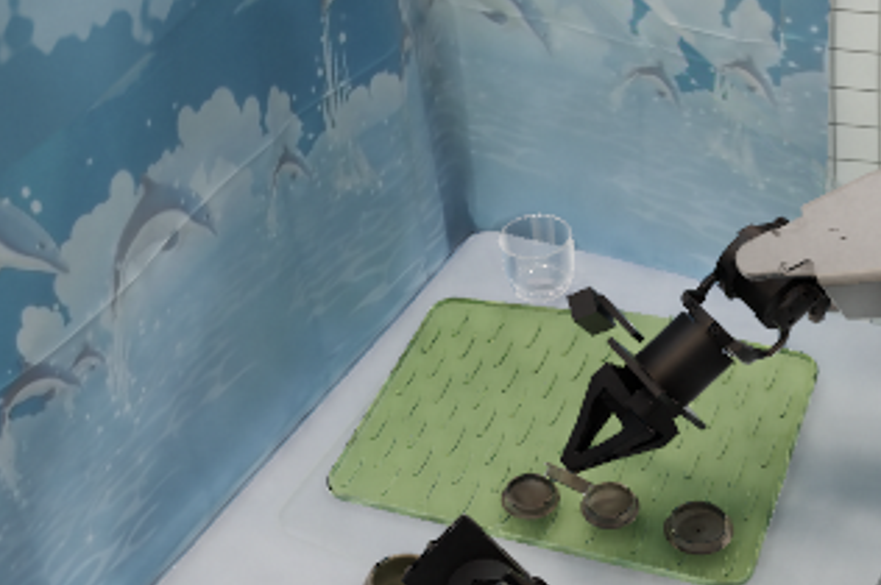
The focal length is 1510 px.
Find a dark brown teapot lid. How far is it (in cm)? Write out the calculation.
Position in the image: (712, 536)
Edge pixels: (663, 527), (733, 527)
Size in pixels = 733 − 663 = 70 px
Real size ≈ 5.7 cm
Depth = focal length × real size / size in pixels = 1510 × 5.7 / 70 = 123.0 cm
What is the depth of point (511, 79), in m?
1.584
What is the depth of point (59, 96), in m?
1.153
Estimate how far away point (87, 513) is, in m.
1.284
